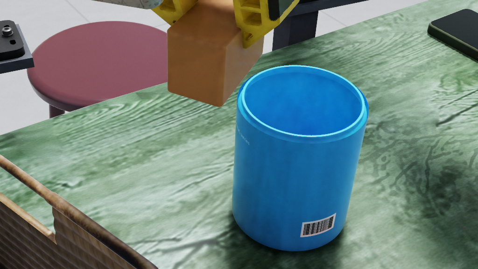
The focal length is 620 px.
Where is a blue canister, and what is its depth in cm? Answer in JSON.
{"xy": [301, 170], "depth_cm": 43.1}
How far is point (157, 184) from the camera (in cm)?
54.1
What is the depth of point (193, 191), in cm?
53.6
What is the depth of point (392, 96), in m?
0.66
